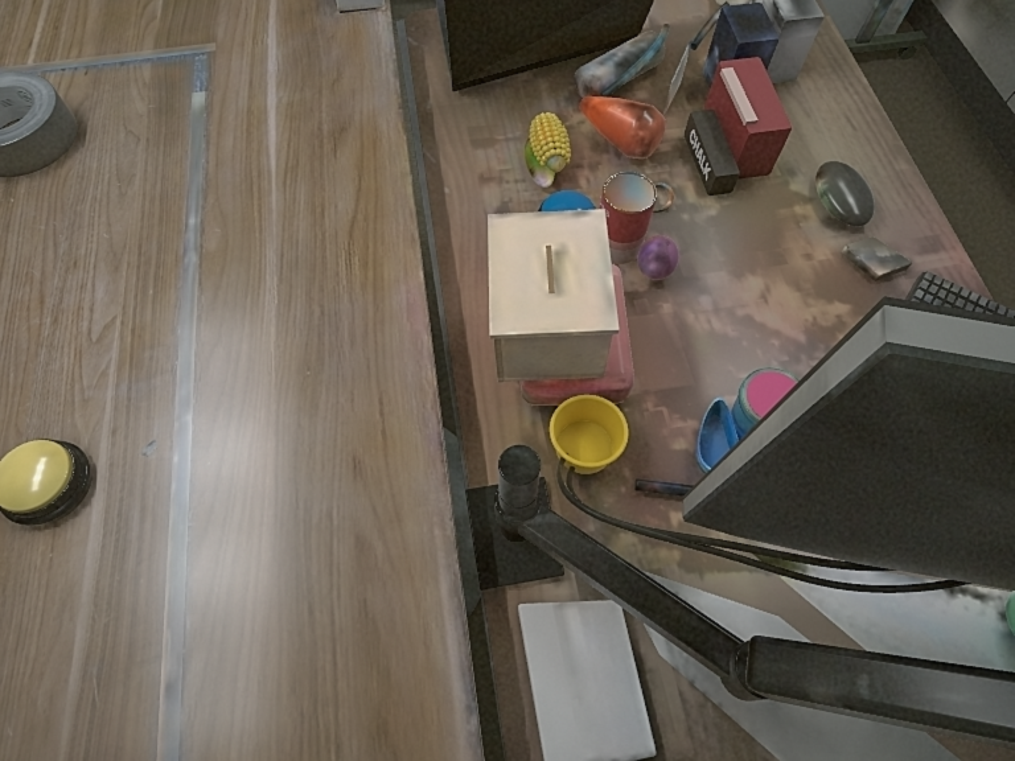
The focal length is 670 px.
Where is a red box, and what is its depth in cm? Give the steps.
Location: (760, 128)
Endpoints: (722, 60), (771, 168)
Span in the image = sqrt((771 - 722)^2 + (168 - 60)^2) = 119 px
Real span ≈ 16.6 cm
Depth = focal length * real span / span in the image = 670 * 16.6 / 119 = 93.5 cm
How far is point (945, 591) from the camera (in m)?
0.70
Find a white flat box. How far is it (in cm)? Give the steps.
Location: (599, 685)
Endpoints: (531, 690), (636, 672)
Span in the image = sqrt((636 - 531)^2 + (690 - 672)^2) = 107 px
Real span ≈ 10.3 cm
Depth = focal length * real span / span in the image = 670 * 10.3 / 107 = 64.5 cm
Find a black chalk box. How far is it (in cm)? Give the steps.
Location: (723, 164)
Endpoints: (694, 111), (727, 192)
Span in the image = sqrt((727 - 694)^2 + (192 - 111)^2) = 87 px
Real span ≈ 13.2 cm
Depth = focal length * real span / span in the image = 670 * 13.2 / 87 = 101.7 cm
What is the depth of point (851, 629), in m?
0.68
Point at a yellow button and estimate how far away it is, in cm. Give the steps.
Location: (48, 477)
Endpoints: (46, 438), (46, 524)
Span in the image = 524 - 438 = 86 px
Real span ≈ 8.3 cm
Depth = focal length * real span / span in the image = 670 * 8.3 / 86 = 64.7 cm
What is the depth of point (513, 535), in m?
0.69
